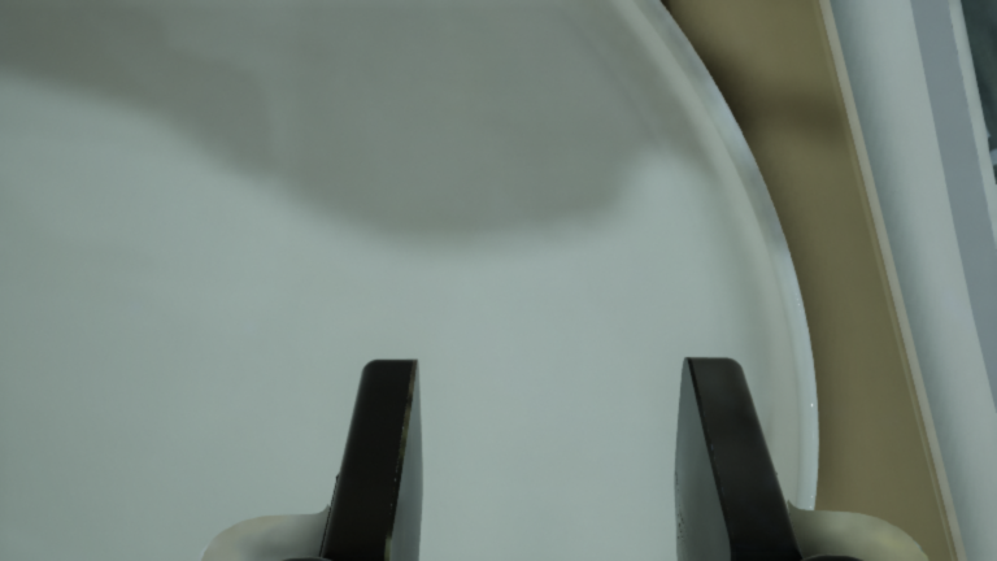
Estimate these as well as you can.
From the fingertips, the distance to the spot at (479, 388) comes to 83 millimeters.
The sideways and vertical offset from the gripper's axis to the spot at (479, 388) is 10 millimeters to the left and 40 millimeters down.
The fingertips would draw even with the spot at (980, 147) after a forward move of 78 millimeters.
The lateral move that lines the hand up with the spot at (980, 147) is 85 millimeters to the right.
